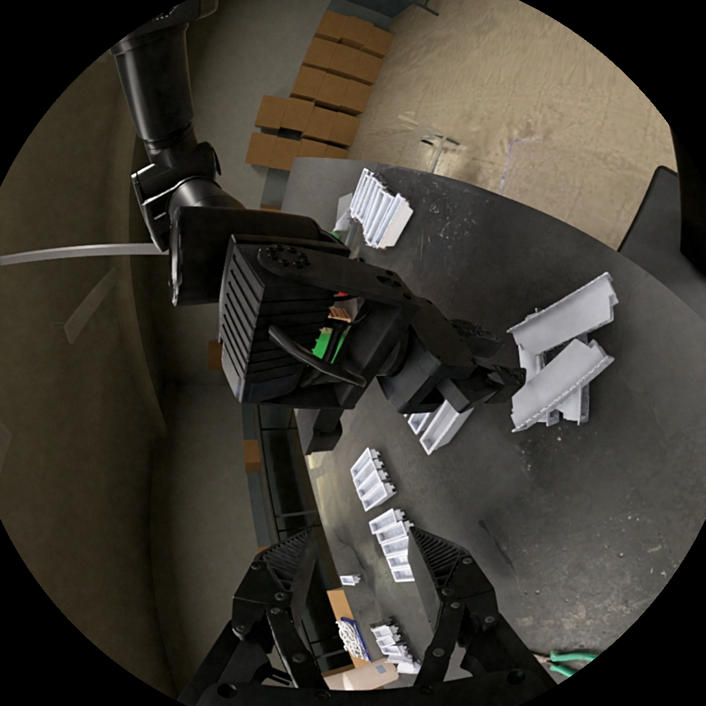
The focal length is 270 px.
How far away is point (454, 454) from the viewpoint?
1.344 feet

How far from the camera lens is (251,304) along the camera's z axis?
11.5 centimetres

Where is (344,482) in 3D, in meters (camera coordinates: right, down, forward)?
(-0.029, 0.433, 0.824)

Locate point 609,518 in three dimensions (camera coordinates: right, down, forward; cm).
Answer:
(28.7, 18.5, 15.9)

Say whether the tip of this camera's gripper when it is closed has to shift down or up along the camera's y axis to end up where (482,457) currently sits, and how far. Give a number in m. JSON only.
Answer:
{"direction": "down", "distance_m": 0.037}

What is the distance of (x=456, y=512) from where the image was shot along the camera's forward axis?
38.5 centimetres

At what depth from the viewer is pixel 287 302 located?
0.378 feet

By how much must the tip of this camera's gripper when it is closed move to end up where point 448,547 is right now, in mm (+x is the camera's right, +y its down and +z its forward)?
(46, -18, -33)

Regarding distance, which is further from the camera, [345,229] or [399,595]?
[345,229]

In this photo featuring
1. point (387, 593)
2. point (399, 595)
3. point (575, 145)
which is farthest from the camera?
point (575, 145)

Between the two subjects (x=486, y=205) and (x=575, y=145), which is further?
(x=575, y=145)

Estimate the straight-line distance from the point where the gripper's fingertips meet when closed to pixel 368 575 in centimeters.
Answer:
75.6

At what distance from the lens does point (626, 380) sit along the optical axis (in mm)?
175

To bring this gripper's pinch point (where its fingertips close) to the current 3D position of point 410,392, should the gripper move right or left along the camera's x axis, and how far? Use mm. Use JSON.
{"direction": "right", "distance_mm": 33}

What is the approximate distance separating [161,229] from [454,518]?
637 mm

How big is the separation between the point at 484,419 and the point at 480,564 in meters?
0.25

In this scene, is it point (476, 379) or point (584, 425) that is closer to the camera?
point (476, 379)

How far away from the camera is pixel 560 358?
0.21 m

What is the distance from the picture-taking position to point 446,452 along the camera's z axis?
0.43 metres

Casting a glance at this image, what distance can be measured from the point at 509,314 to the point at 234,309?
343 millimetres

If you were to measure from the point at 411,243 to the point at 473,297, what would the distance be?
8.62 inches

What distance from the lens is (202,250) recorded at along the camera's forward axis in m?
0.14

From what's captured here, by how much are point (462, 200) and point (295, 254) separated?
0.41m

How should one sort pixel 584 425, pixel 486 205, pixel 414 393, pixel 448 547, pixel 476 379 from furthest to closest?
pixel 486 205, pixel 584 425, pixel 476 379, pixel 414 393, pixel 448 547

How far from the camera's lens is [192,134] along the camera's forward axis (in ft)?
0.79

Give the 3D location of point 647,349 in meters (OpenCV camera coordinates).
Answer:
(0.296, -0.003, 0.153)

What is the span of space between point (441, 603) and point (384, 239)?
61.8 centimetres
